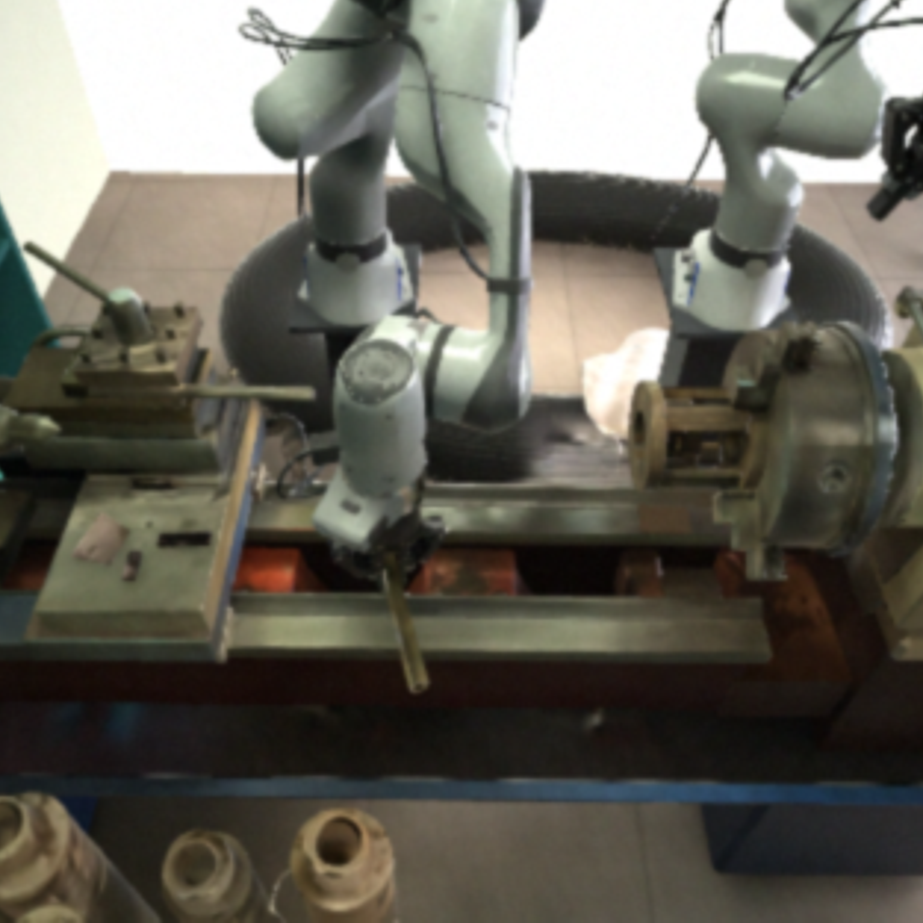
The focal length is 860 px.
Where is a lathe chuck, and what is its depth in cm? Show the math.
Location: (777, 473)
Edges: (684, 489), (893, 403)
Apparent span = √((893 − 684)² + (489 − 403)²) = 226 px
Physical span ≈ 22.0 cm
Distance from the camera = focal length × physical span / apparent span = 860 × 22.0 / 226 = 83.7 cm
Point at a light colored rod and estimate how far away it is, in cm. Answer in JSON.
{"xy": [405, 632], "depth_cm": 98.4}
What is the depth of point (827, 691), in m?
1.155
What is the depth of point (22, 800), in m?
1.022
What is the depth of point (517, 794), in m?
1.161
